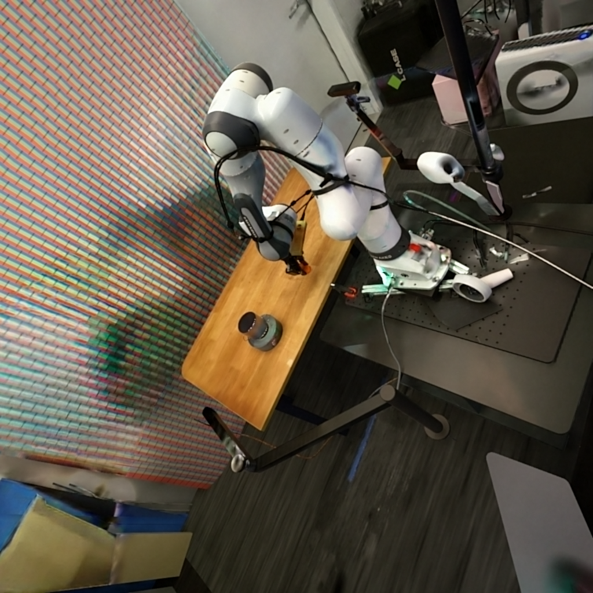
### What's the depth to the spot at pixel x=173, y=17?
About 5.2 feet.

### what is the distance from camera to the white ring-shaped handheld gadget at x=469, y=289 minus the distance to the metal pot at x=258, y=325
About -1.2 feet.

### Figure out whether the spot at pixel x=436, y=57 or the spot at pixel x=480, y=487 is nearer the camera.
The spot at pixel x=480, y=487.

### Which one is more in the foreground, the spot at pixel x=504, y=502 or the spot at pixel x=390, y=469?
The spot at pixel x=504, y=502.

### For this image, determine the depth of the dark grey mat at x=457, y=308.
About 3.2 feet.

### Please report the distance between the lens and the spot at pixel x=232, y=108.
About 2.3 feet.

